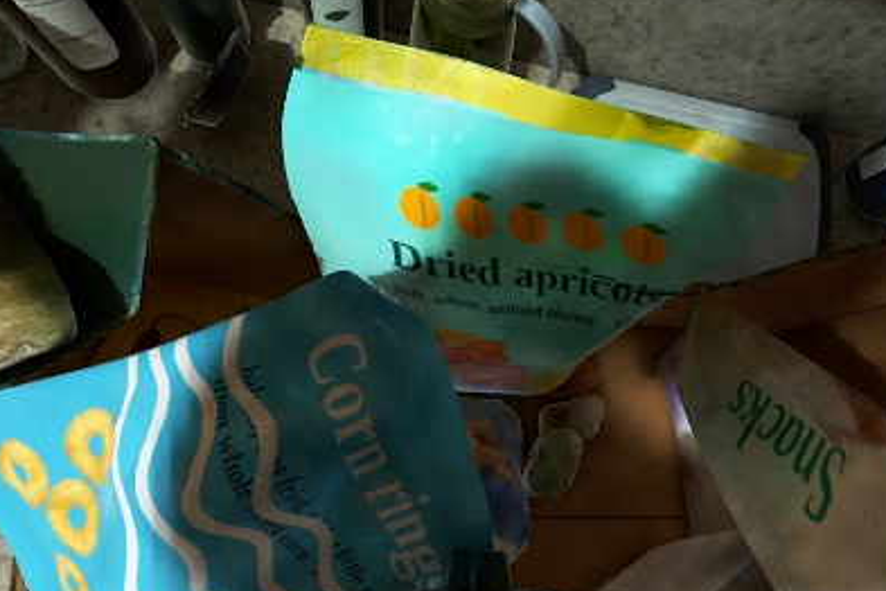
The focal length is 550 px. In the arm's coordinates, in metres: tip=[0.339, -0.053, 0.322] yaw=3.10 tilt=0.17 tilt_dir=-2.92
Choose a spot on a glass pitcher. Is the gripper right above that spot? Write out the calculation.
Glass pitcher: at (467, 14)
Going straight down, the gripper lands at: (428, 488)
Gap right in the picture ≈ 0.023 m
Gap up in the picture ≈ 0.345 m
Picture right, in the arm's axes = (cos(yaw), sin(yaw)) = (cos(3.10), sin(3.10)) = (-0.999, 0.042)
Picture up, in the arm's axes = (-sin(yaw), cos(yaw)) = (-0.042, -0.999)
Move = gap right × picture right + gap up × picture up = 0.023 × (-0.999, 0.042) + 0.345 × (-0.042, -0.999) = (-0.037, -0.344) m
New position = tip + move = (0.339, -0.053) + (-0.037, -0.344) = (0.302, -0.397) m
Distance to move = √((-0.037)² + (-0.344)²) = 0.346 m
Lined up (within 0.02 m)? 0.346 ≥ 0.02, so no
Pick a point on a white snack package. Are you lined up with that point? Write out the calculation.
White snack package: at (772, 447)
Going straight down, the gripper lands at: (428, 488)
Gap right in the picture ≈ 0.154 m
Gap up in the picture ≈ 0.035 m
Picture right, in the arm's axes = (cos(yaw), sin(yaw)) = (cos(3.10), sin(3.10)) = (-0.999, 0.042)
Picture up, in the arm's axes = (-sin(yaw), cos(yaw)) = (-0.042, -0.999)
Move = gap right × picture right + gap up × picture up = 0.154 × (-0.999, 0.042) + 0.035 × (-0.042, -0.999) = (-0.155, -0.028) m
New position = tip + move = (0.339, -0.053) + (-0.155, -0.028) = (0.184, -0.081) m
Distance to move = √((-0.155)² + (-0.028)²) = 0.158 m
Lined up (within 0.02 m)? 0.158 ≥ 0.02, so no
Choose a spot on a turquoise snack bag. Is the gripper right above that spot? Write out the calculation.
Turquoise snack bag: at (508, 197)
Going straight down, the gripper lands at: (428, 488)
Gap right in the picture ≈ 0.028 m
Gap up in the picture ≈ 0.160 m
Picture right, in the arm's axes = (cos(yaw), sin(yaw)) = (cos(3.10), sin(3.10)) = (-0.999, 0.042)
Picture up, in the arm's axes = (-sin(yaw), cos(yaw)) = (-0.042, -0.999)
Move = gap right × picture right + gap up × picture up = 0.028 × (-0.999, 0.042) + 0.160 × (-0.042, -0.999) = (-0.035, -0.159) m
New position = tip + move = (0.339, -0.053) + (-0.035, -0.159) = (0.304, -0.212) m
Distance to move = √((-0.035)² + (-0.159)²) = 0.163 m
Lined up (within 0.02 m)? 0.163 ≥ 0.02, so no
